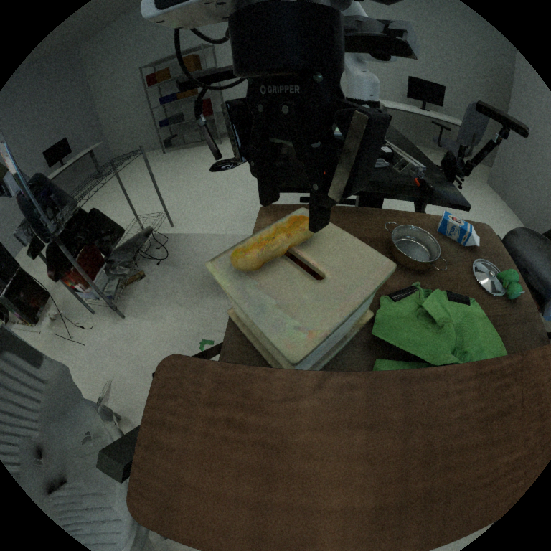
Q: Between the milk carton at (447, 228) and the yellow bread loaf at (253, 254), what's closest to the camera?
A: yellow bread loaf
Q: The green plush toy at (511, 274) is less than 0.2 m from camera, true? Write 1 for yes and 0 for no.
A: 0
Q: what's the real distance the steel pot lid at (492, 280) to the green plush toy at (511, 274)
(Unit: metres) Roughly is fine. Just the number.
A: 0.05
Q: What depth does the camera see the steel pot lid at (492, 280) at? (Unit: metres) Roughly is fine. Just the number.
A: 0.30
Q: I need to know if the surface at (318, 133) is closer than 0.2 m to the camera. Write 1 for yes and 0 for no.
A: 1
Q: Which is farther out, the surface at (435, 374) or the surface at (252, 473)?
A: surface at (435, 374)
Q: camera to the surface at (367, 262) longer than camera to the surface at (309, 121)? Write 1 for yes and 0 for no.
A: 1
